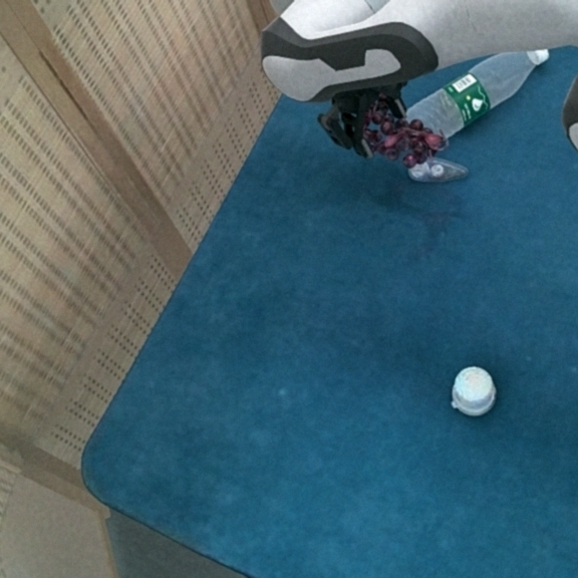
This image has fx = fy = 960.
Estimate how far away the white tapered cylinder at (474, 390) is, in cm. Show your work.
True size ≈ 5.9 cm
Edge pixels: (474, 367), (474, 412)
Size in the image = 412 − 367 = 45 px
Distance = focal length × true size ÷ size in the image = 960 × 5.9 ÷ 45 = 125.9 cm
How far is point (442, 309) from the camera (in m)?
1.30
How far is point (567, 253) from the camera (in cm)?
131.1
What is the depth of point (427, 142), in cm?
126.2
